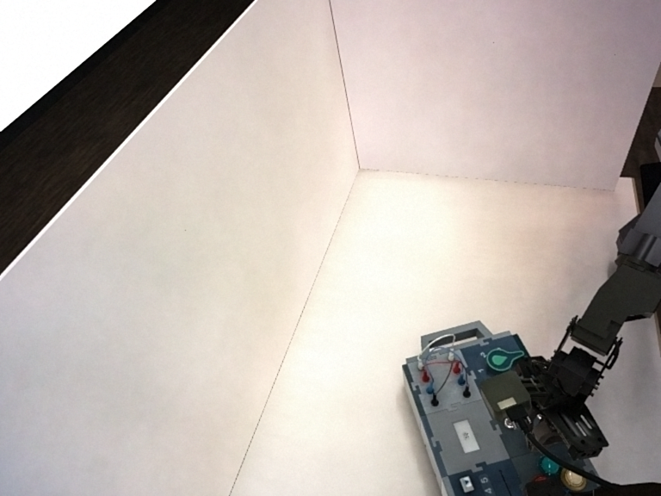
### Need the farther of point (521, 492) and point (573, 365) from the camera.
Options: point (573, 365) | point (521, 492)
point (521, 492)

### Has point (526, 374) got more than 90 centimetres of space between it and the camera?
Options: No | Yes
No

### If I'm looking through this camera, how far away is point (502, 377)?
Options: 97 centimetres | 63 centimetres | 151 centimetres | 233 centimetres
63 centimetres

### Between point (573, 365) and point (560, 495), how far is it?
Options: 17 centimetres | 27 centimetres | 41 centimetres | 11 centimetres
17 centimetres

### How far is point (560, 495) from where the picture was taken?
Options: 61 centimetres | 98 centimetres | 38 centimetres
61 centimetres

